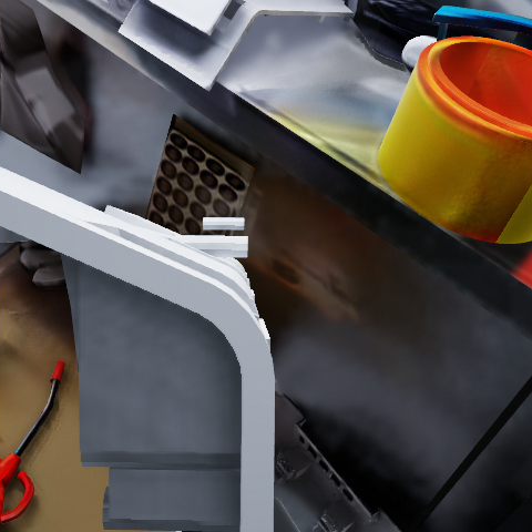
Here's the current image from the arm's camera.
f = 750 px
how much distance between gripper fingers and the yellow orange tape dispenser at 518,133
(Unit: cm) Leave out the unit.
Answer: 24.2
